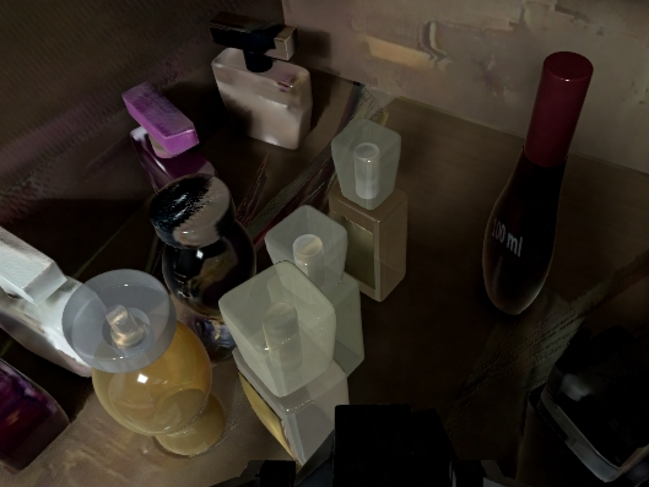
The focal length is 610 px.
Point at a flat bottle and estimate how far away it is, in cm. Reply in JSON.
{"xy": [243, 81], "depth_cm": 49.0}
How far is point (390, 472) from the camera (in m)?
0.195
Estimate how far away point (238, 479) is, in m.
0.178
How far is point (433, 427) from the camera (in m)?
0.248
